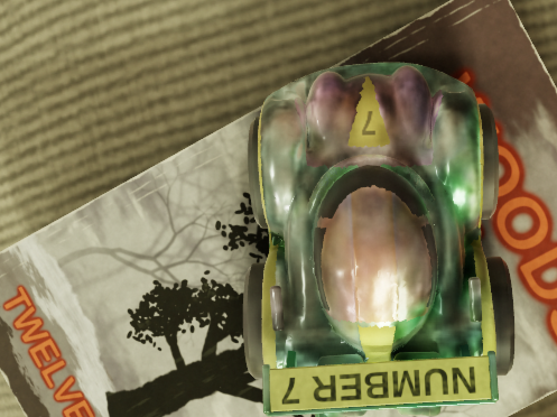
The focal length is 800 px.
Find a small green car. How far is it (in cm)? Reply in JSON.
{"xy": [397, 281], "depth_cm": 16.7}
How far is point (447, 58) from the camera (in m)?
0.215
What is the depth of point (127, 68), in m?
0.251
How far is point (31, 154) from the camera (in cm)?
26.5
